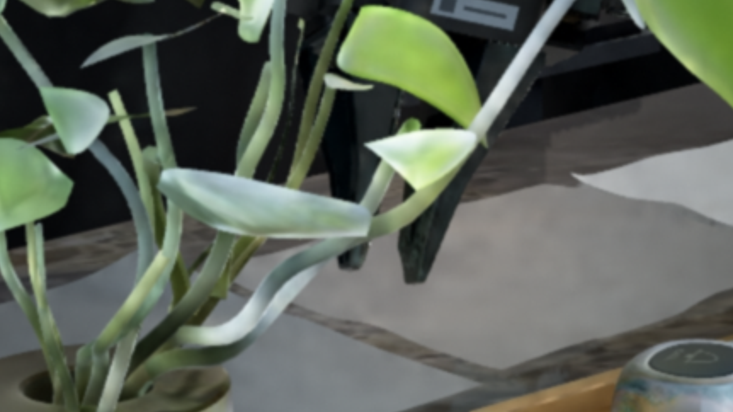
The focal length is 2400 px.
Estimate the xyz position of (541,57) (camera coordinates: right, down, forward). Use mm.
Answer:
(55, -47, 755)

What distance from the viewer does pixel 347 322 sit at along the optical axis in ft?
3.248

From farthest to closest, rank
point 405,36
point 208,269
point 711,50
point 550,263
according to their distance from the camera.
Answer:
point 550,263
point 405,36
point 208,269
point 711,50

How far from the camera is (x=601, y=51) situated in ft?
4.701

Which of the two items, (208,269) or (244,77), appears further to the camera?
(244,77)

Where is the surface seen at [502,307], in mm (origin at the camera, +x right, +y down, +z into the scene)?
(57, 42, 999)

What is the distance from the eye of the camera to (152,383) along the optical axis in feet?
1.796

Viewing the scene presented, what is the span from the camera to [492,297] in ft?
3.320

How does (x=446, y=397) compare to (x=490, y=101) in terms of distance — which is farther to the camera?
(x=446, y=397)

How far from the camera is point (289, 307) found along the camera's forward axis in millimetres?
1012

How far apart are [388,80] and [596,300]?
0.464 m

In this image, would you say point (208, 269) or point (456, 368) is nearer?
point (208, 269)

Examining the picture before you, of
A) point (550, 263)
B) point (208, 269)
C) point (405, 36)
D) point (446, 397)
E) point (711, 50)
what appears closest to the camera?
point (711, 50)

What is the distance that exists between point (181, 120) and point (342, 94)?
4.197 feet

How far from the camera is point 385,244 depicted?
109.1 cm

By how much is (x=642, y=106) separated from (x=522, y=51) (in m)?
0.867

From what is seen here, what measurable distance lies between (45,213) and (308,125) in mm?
93

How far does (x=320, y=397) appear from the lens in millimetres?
900

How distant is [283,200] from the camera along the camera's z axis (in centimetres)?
45.1

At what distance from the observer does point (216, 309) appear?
1.006 meters

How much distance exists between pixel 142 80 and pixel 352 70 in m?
1.506

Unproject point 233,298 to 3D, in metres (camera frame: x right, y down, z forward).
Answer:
(-0.056, 0.039, 1.014)

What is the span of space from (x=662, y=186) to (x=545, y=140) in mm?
119
